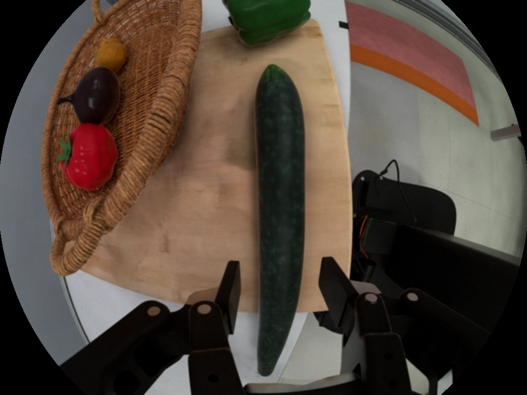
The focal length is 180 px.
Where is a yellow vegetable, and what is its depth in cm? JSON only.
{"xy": [116, 58], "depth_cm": 14.5}
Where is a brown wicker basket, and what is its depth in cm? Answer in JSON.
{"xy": [164, 121], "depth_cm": 8.8}
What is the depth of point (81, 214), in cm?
12.9
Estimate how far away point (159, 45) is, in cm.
17.0
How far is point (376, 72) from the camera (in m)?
0.61
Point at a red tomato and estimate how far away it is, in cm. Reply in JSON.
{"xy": [88, 153], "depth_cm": 12.4}
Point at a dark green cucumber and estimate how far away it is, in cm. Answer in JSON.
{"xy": [288, 212], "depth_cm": 12.6}
